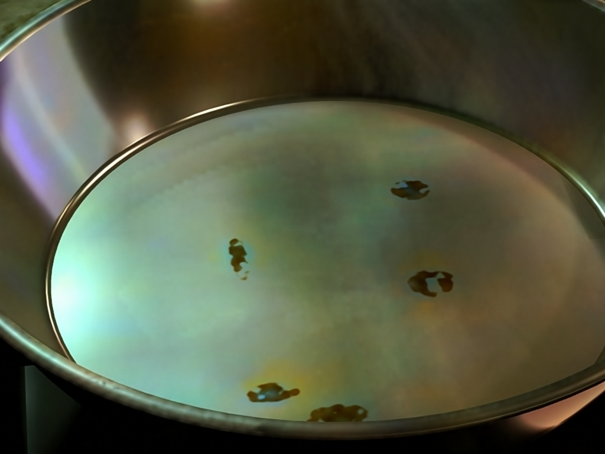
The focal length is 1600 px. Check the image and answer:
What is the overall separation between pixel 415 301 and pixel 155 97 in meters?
0.14

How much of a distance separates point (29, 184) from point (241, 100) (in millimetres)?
102

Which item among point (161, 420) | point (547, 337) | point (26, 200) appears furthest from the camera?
point (26, 200)

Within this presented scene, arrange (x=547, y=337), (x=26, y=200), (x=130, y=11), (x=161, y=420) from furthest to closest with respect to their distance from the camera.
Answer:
(x=130, y=11), (x=26, y=200), (x=547, y=337), (x=161, y=420)

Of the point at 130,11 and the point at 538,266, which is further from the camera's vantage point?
the point at 130,11

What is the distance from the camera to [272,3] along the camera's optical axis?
62.7 cm

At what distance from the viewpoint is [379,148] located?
0.61m

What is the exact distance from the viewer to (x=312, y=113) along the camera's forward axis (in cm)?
62.6

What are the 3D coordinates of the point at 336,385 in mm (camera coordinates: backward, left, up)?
(-509, -11, -50)

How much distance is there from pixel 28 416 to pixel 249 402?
4.07 inches

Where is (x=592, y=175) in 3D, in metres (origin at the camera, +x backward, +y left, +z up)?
(-0.584, -0.106, 0.019)

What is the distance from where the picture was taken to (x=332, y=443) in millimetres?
430

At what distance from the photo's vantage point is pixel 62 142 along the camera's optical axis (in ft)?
1.92

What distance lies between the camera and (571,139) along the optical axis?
595mm

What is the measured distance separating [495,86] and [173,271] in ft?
0.50

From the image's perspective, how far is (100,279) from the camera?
550 millimetres

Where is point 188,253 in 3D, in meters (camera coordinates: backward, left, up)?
(-0.560, 0.040, -0.009)

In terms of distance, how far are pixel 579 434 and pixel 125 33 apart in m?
0.23

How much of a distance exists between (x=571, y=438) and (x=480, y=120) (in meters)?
0.13

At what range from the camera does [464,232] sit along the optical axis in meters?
0.57

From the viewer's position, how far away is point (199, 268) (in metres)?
0.55

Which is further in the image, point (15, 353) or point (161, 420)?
point (15, 353)

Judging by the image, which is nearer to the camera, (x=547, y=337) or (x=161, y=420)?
(x=161, y=420)
